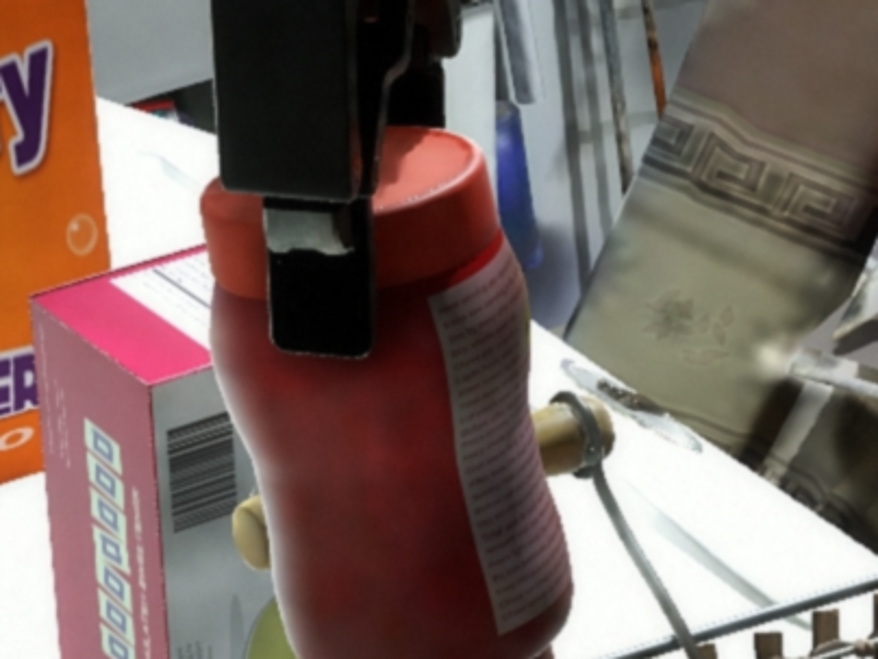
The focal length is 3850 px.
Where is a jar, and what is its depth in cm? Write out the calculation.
Position in the image: (450, 549)
Edges: (265, 516), (543, 465)
Span in pixels = √((543 − 265)² + (516 − 465)²) = 283 px
Actual span ≈ 6.2 cm
Distance from the camera = focal length × actual span / span in pixels = 3850 × 6.2 / 283 = 84.3 cm
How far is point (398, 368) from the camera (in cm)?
80.3
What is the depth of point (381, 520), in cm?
82.2
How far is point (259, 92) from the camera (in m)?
0.746
